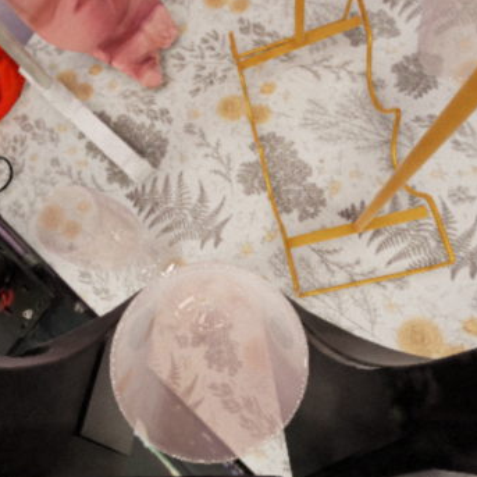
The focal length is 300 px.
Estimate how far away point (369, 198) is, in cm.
36.4
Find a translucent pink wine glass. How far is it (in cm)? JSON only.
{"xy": [181, 384], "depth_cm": 12.6}
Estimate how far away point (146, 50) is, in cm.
43.3
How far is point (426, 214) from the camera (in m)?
0.304
